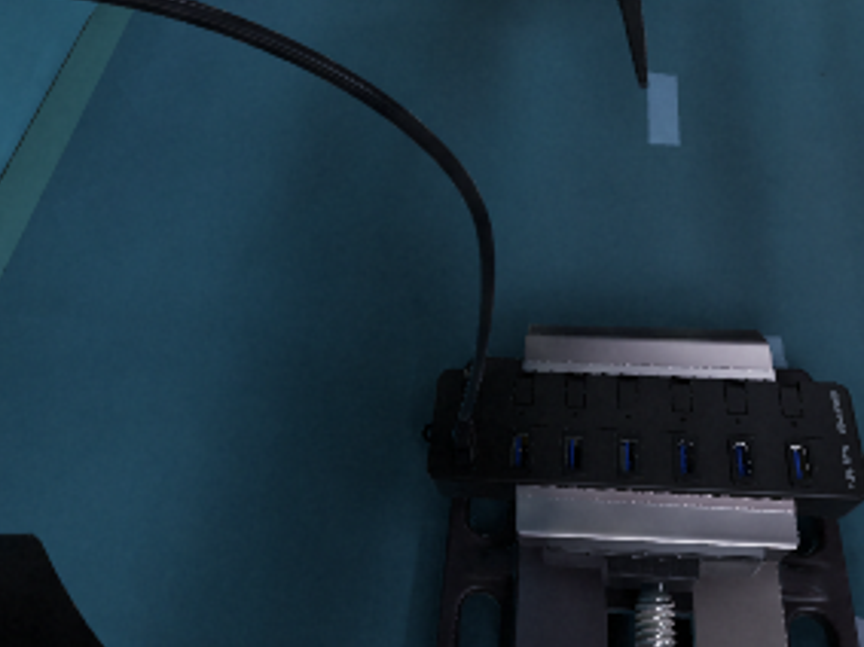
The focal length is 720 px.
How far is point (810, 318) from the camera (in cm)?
36.2
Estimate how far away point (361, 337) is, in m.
0.372
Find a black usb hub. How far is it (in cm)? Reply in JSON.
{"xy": [575, 431], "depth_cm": 27.9}
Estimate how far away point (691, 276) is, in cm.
37.9
